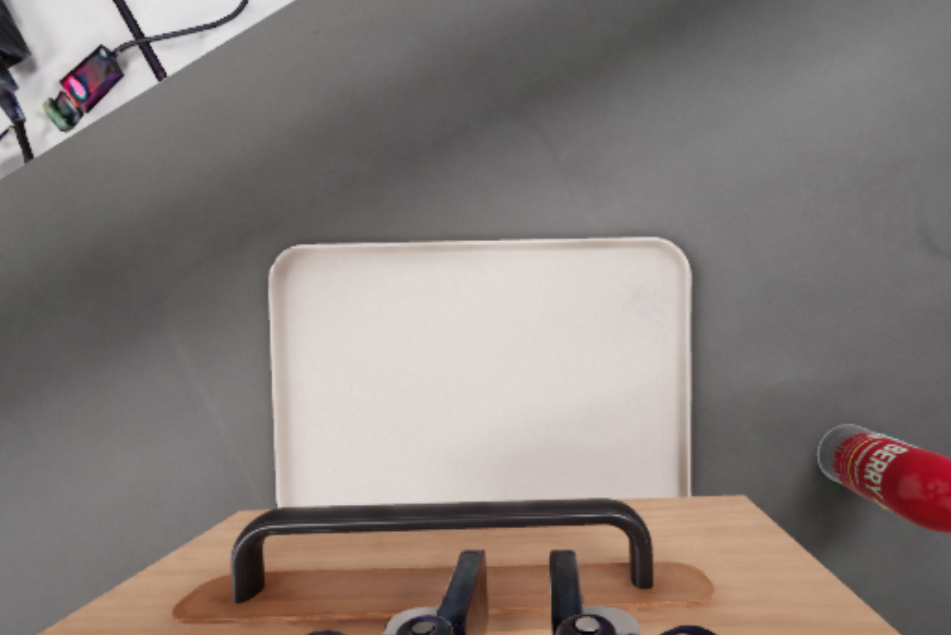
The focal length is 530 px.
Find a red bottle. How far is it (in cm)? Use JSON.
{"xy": [885, 463], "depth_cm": 38.4}
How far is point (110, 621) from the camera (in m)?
0.203
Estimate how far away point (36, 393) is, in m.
0.507
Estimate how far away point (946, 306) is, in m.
0.467
